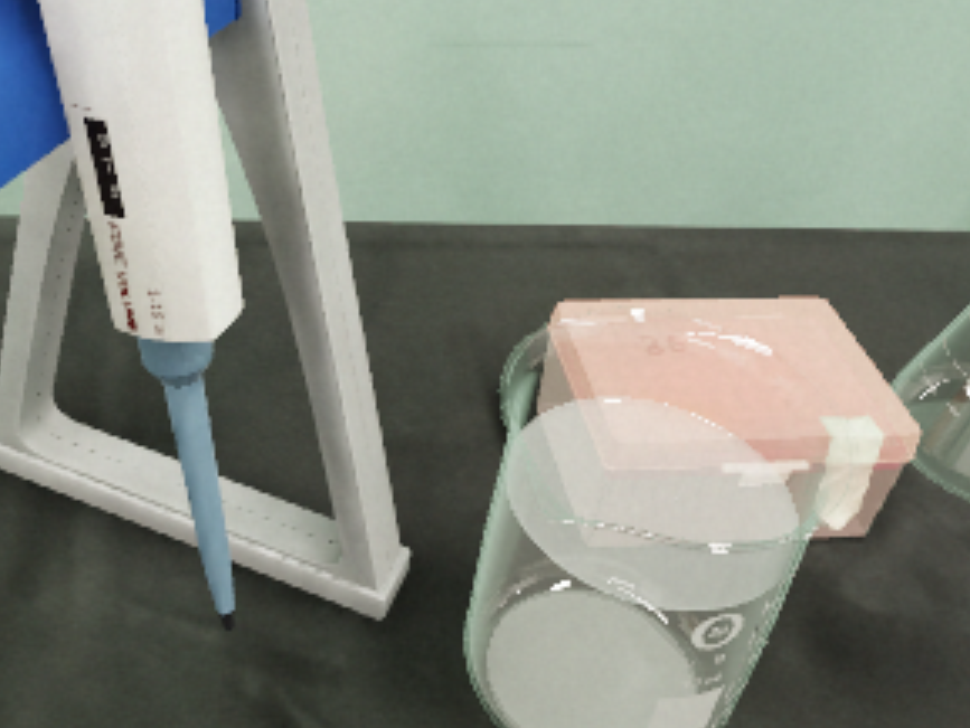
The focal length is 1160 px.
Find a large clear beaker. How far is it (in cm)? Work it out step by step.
Pixel: (615, 501)
Edges: (500, 467), (775, 620)
Size in pixels = √((775 - 500)² + (620 - 467)²) = 315 px
True size ≈ 8.2 cm
Depth = focal length · true size / size in pixels = 1160 · 8.2 / 315 = 30.2 cm
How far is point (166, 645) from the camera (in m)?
0.38
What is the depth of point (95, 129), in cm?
22.2
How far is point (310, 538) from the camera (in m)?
0.40
